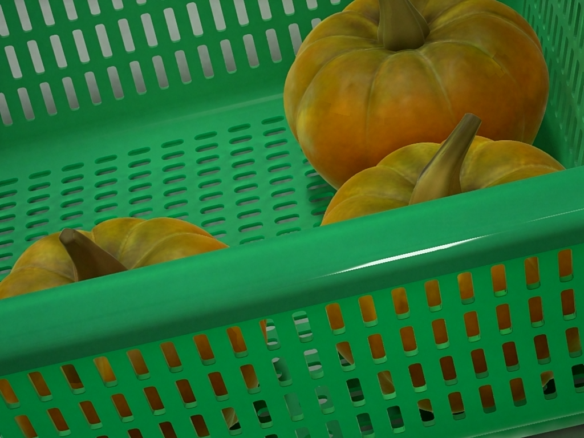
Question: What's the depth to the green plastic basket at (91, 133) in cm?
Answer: 62.3

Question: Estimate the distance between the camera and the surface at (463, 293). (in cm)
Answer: 44.4

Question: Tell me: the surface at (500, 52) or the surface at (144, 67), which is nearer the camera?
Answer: surface at (500, 52)

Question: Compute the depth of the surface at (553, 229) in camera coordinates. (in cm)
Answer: 37.8

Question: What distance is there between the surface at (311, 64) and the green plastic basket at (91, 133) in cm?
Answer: 11.7

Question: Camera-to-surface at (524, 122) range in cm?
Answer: 52.9

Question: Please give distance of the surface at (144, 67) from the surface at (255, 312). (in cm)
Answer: 24.6

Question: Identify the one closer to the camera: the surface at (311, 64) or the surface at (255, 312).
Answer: surface at (255, 312)

